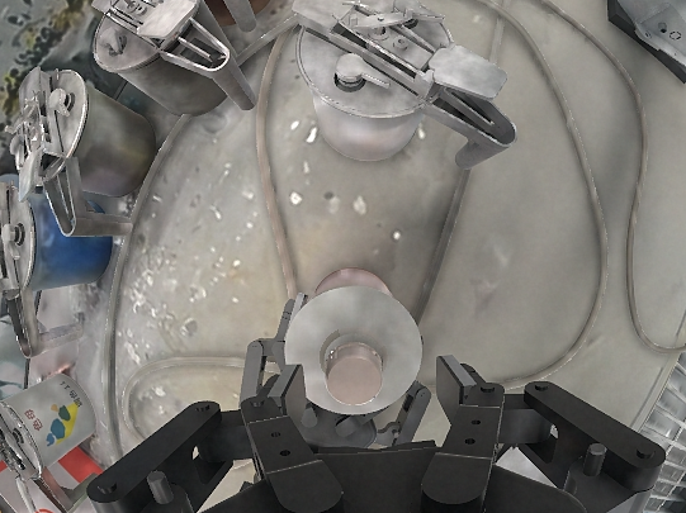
<question>what depth is the dark grey paint can @ <188, 55> at</question>
<answer>Around 218 millimeters</answer>
<question>Looking at this photo, what's the depth of the spot at <616, 355>?</question>
<answer>Around 340 millimeters</answer>
<question>Is the spot at <654, 131> or is the spot at <118, 138> the farther one from the camera?</question>
<answer>The spot at <654, 131></answer>
<question>Which is further into the scene, the air hose @ <543, 63> or the spot at <556, 409>?</question>
<answer>The air hose @ <543, 63></answer>
<question>What is the Euclidean distance between the air hose @ <543, 63> and the dark grey paint can @ <188, 55>?</question>
<answer>Around 395 millimeters</answer>
<question>Estimate, in the real 3D scene, the distance from the spot at <118, 138> to the spot at <616, 355>.</question>
<answer>Around 660 millimeters</answer>
